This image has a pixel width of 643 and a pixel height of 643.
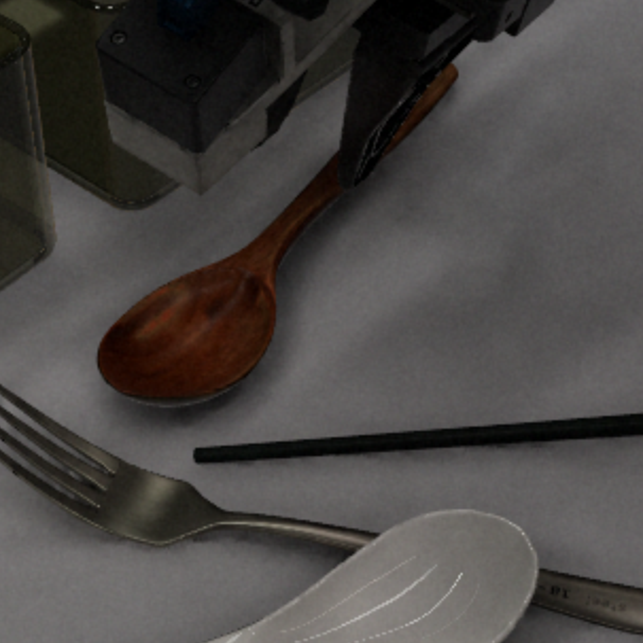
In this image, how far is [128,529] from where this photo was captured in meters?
0.571

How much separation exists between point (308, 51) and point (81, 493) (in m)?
0.130

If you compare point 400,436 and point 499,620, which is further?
point 400,436

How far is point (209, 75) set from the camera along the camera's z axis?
0.511m

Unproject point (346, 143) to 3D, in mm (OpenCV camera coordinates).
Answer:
(7, -50, 624)

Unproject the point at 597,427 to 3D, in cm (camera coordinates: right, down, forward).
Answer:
(7.4, 2.8, 59.1)

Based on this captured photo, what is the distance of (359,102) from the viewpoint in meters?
0.603

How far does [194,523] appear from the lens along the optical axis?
0.572m

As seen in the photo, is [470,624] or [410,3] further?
[410,3]

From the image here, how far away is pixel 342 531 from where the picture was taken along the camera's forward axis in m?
0.563

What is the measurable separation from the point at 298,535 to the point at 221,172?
0.095 meters

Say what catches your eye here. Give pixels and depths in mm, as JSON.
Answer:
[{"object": "brown wooden spoon", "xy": [179, 353], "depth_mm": 619}, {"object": "white soup spoon", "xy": [431, 571], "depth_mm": 552}, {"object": "steel fork", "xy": [172, 512], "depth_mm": 576}]

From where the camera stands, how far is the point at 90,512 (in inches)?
22.49

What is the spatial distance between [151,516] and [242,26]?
0.446 ft

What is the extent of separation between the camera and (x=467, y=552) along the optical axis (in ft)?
1.803

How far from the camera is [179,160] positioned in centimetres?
53.7

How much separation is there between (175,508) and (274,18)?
136 mm

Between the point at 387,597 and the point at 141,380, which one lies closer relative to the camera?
the point at 387,597
